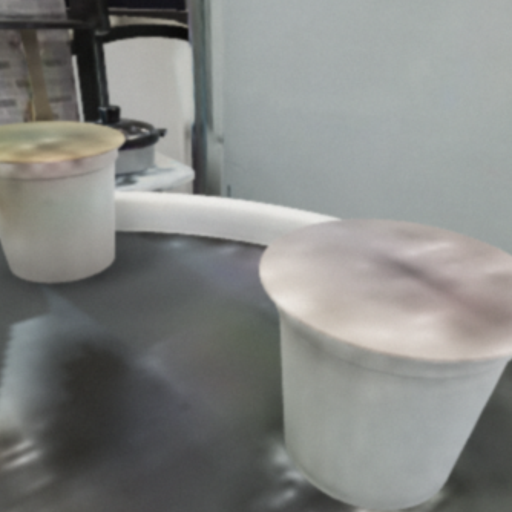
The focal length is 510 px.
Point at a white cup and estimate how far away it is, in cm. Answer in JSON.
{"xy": [51, 233], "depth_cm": 16.0}
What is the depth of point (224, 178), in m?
1.244
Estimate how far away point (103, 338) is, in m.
0.145
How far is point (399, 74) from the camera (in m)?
0.890
